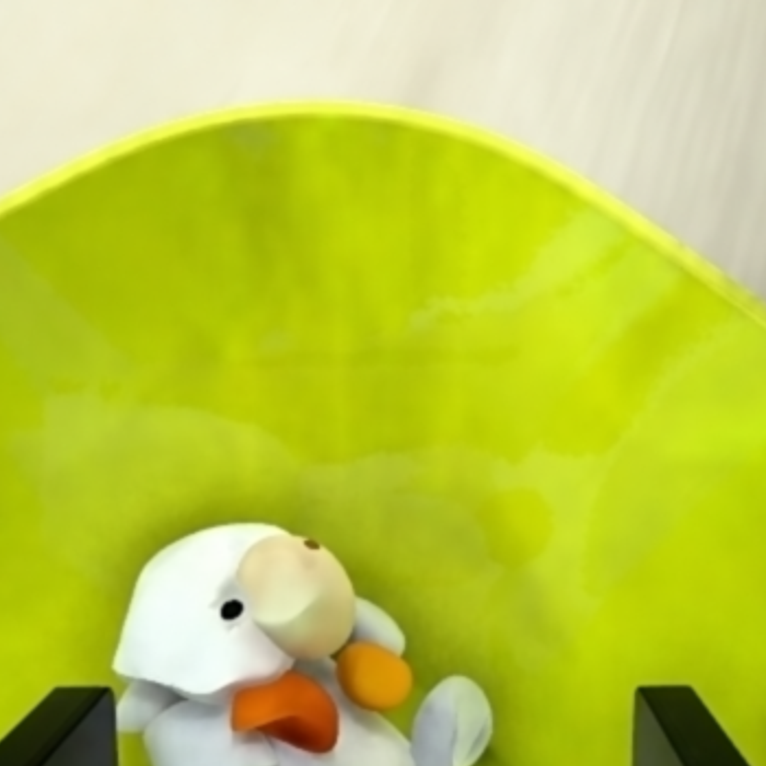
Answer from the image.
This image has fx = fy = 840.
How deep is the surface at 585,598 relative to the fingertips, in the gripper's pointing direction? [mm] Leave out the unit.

18

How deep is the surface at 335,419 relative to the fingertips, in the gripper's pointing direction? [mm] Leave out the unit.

27

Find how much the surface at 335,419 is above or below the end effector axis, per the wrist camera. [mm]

up 39

